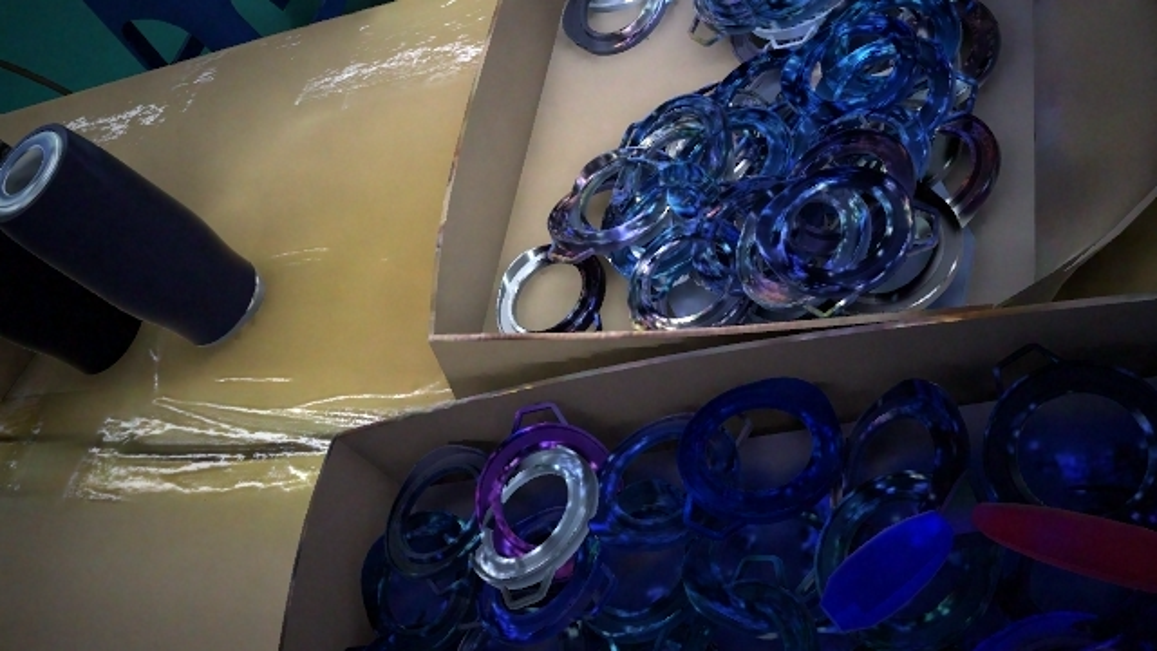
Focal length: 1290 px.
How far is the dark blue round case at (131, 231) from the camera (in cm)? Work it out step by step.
Real size ≈ 7.8 cm
Opposite edges: (92, 292), (160, 189)
Size in pixels = √((160 − 92)² + (292 − 189)²) = 123 px
Depth = focal length × real size / size in pixels = 1290 × 7.8 / 123 = 81.8 cm
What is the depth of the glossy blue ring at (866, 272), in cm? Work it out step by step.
Real size ≈ 7.1 cm
Opposite edges: (777, 275), (903, 186)
Size in pixels = √((903 − 777)² + (275 − 186)²) = 154 px
Depth = focal length × real size / size in pixels = 1290 × 7.1 / 154 = 59.5 cm
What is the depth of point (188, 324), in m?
0.853
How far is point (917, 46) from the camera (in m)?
0.650
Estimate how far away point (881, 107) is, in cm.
64.4
